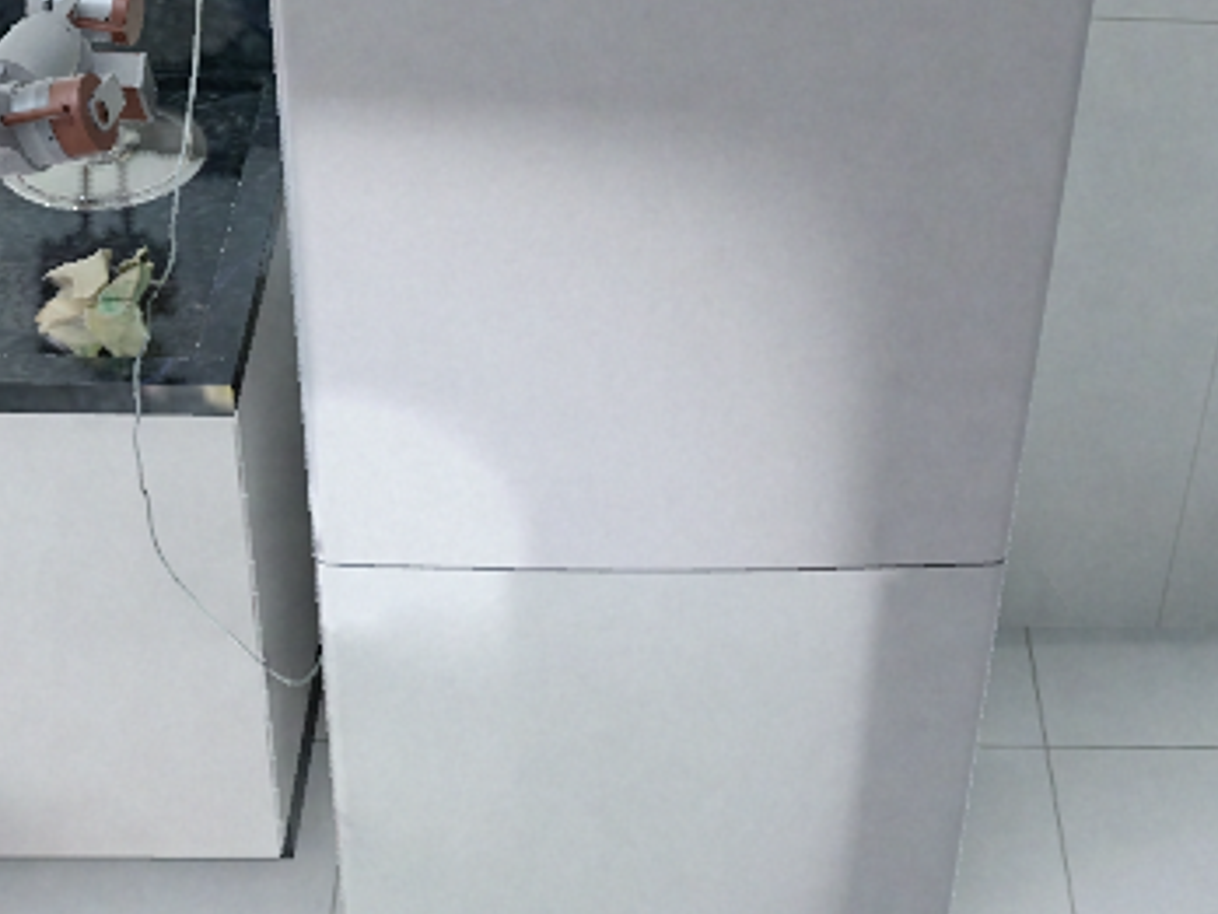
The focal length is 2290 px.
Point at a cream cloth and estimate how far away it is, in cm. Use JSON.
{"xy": [89, 327], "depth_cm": 236.3}
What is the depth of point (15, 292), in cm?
246.3
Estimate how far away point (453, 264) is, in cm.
206.2
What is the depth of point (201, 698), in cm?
267.5
